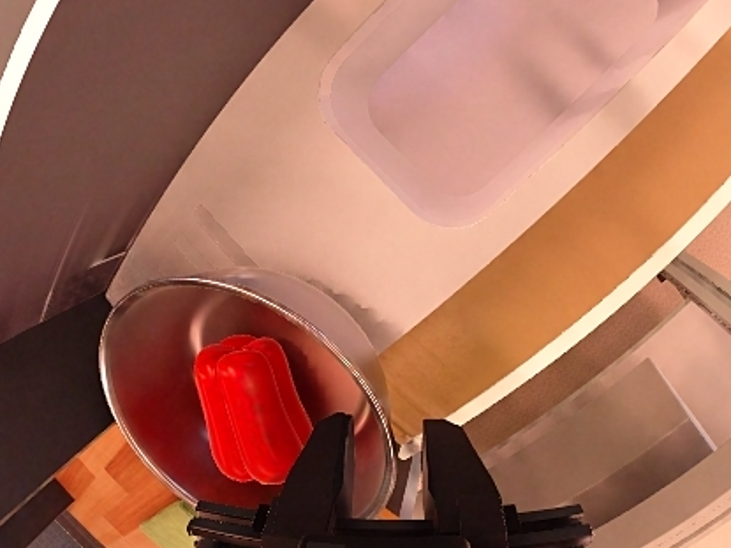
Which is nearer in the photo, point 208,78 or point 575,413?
point 208,78

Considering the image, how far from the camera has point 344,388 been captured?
0.570 ft

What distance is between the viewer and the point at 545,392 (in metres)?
0.733

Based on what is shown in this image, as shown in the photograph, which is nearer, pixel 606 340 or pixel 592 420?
pixel 592 420

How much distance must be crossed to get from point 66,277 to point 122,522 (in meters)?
0.324

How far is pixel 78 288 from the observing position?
17.0 cm

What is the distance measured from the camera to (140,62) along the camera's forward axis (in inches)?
3.71

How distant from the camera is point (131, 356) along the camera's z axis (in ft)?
0.516

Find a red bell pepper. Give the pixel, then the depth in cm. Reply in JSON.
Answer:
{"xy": [258, 377], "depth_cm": 14.6}

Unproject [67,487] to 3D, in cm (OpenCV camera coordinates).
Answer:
(-32.0, 23.6, 34.6)

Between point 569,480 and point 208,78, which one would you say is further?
point 569,480

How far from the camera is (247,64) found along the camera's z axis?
0.459ft

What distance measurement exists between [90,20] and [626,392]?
23.40 inches

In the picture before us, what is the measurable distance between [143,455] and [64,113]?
0.454 feet

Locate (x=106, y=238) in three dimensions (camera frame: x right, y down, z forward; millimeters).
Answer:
(-111, -12, 160)

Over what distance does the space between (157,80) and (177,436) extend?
14.9cm

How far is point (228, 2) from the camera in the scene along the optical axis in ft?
0.330

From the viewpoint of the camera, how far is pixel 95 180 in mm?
122
